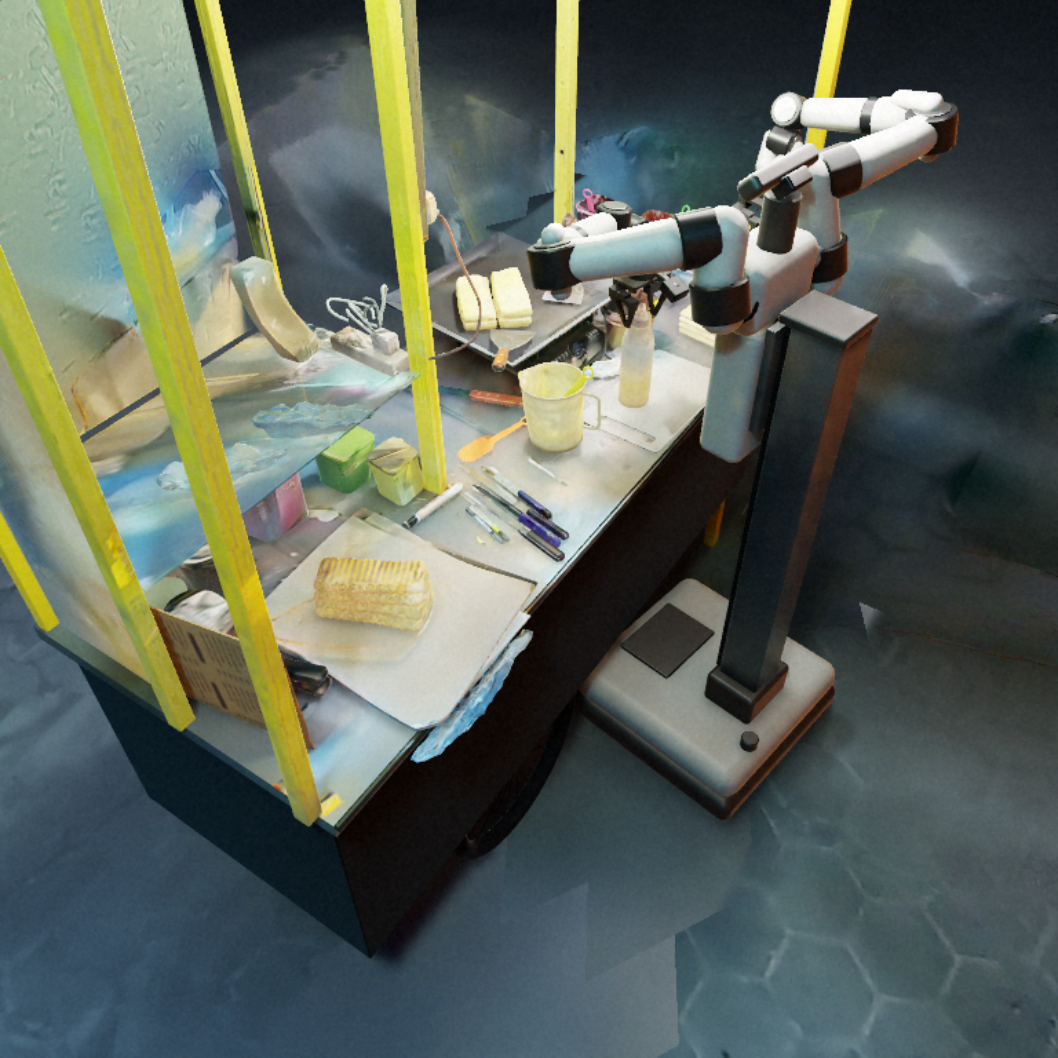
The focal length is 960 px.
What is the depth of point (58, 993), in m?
2.014
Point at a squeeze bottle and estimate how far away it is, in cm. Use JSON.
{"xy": [638, 367], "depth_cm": 198.5}
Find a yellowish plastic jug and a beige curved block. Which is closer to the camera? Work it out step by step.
Yellowish plastic jug: pixel (564, 431), depth ~ 192.0 cm
Beige curved block: pixel (296, 342), depth ~ 168.0 cm
Depths: 168.0 < 192.0
Closer to the camera: beige curved block
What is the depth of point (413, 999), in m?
2.003
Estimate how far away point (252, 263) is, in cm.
162.1
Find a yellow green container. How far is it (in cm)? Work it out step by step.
Pixel: (405, 481)
Edges: (377, 486), (421, 475)
Apparent size = sqrt((421 - 377)**2 + (486 - 475)**2) = 45 px
True size ~ 8.6 cm
Depth = focal length * true size / apparent size = 960 * 8.6 / 45 = 183.5 cm
